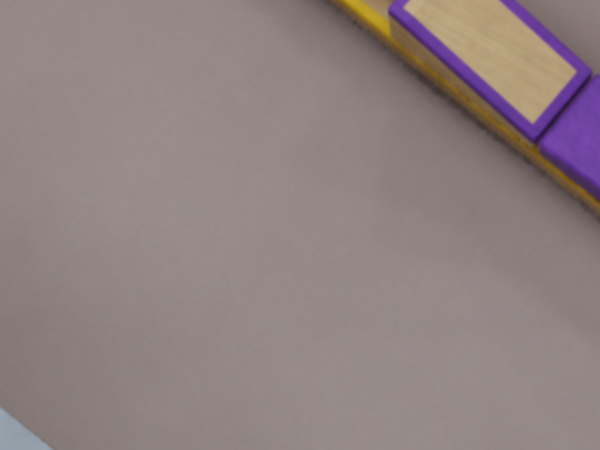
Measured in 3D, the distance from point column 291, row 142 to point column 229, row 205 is 3.0 centimeters.
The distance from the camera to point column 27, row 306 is 111.6 centimeters.
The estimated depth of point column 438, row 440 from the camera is 109.8 centimeters.
